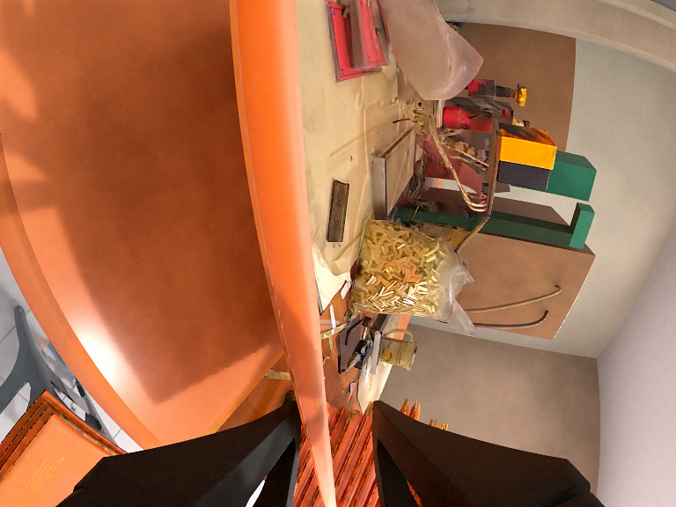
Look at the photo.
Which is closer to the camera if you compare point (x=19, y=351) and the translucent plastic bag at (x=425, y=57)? The translucent plastic bag at (x=425, y=57)
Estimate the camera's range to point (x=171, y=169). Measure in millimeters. About 151 millimeters
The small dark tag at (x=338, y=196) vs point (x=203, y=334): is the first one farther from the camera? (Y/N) Y
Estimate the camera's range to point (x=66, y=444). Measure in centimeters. About 26.9 centimeters
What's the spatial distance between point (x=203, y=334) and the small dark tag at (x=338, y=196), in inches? About 9.4 inches
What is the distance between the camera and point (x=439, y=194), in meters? About 1.027 meters
